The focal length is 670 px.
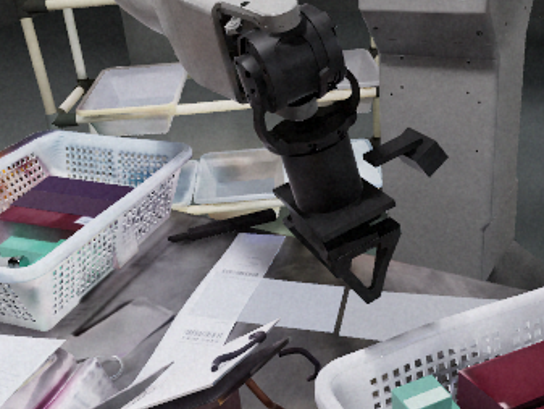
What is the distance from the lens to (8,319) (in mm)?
881

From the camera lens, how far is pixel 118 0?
667 mm

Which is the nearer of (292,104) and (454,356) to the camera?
(292,104)

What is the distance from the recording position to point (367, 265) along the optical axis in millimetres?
929

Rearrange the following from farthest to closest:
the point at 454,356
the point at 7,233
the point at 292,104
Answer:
1. the point at 7,233
2. the point at 454,356
3. the point at 292,104

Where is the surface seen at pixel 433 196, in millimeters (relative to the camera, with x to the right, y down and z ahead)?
(259, -13, 1071)

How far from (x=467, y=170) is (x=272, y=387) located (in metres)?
0.484

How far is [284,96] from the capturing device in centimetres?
47.8

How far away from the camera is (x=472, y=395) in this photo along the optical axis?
22.99 inches

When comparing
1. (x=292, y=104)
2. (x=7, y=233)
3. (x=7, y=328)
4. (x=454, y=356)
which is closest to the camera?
(x=292, y=104)

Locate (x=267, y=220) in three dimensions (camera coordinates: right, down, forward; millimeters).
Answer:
(-7, 26, 1061)

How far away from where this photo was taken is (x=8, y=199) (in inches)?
43.38

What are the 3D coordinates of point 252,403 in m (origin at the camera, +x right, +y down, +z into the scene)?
(-0.020, 0.210, 0.714)

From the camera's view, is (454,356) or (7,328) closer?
(454,356)

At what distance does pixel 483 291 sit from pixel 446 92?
0.307 meters

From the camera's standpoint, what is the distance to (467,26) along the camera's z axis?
882 millimetres

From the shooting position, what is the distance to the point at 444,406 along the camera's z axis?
0.508 meters

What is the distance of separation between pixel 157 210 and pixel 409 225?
41.5cm

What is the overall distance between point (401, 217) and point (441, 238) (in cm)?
7.5

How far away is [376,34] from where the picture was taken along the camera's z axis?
0.974m

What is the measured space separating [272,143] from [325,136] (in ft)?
0.131

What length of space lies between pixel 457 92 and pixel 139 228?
514mm
